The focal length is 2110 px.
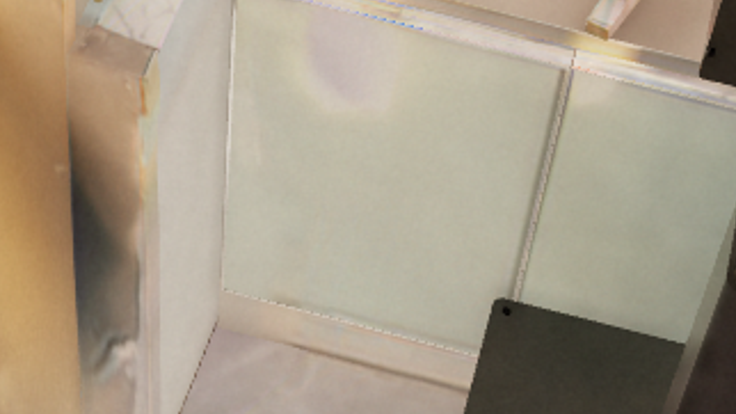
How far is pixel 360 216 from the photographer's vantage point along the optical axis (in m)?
2.589

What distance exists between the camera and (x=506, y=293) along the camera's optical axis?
8.642 ft

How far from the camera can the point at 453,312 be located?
2692mm

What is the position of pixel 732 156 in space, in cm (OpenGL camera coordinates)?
(40.5, 5.6, -233.4)

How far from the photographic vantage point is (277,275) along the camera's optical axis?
8.954ft

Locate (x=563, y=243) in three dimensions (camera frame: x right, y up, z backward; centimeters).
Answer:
(23.5, -4.4, -252.8)

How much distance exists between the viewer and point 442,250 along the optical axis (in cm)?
259.9

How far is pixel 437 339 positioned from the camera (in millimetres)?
2748

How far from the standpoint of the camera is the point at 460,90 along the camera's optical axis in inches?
93.11

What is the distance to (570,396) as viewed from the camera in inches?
99.55

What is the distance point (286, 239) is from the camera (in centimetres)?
266.3
